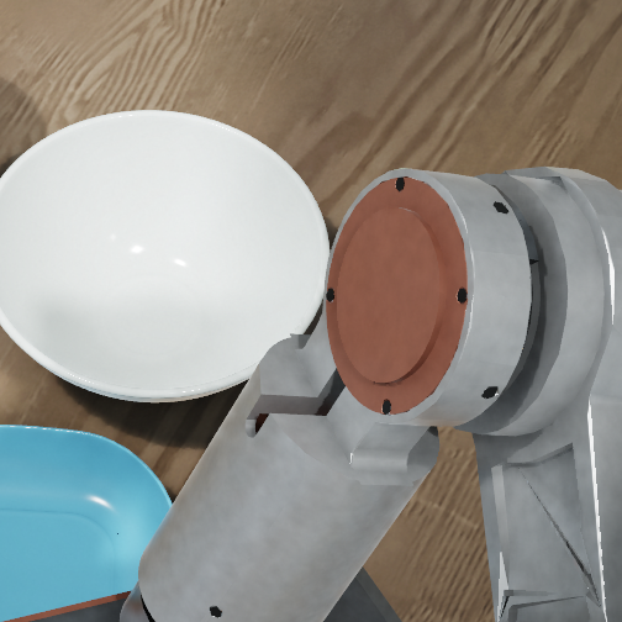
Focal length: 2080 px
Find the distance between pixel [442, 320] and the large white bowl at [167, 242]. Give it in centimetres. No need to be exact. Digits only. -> 43
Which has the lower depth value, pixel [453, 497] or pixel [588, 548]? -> pixel [588, 548]
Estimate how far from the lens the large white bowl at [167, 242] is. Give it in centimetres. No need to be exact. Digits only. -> 91
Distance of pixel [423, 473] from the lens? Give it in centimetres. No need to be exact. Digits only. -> 53
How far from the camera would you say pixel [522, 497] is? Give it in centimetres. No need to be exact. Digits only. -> 53
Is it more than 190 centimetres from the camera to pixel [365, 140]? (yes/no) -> no
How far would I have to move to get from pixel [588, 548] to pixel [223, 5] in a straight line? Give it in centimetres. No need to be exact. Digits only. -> 56
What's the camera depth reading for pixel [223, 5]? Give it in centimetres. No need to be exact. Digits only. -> 101
